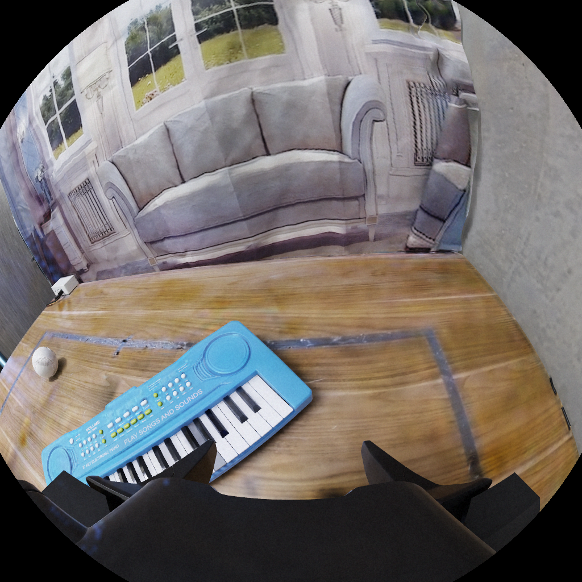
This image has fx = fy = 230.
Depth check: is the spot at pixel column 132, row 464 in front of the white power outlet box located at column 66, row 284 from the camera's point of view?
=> Yes
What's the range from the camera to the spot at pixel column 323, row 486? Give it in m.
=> It's about 0.184 m away.
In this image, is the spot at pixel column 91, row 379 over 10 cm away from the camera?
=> Yes
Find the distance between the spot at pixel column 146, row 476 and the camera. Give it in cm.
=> 16.0 cm or so.
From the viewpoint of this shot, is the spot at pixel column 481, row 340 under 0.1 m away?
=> No
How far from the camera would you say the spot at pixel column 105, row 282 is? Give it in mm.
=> It's roughly 604 mm from the lens.
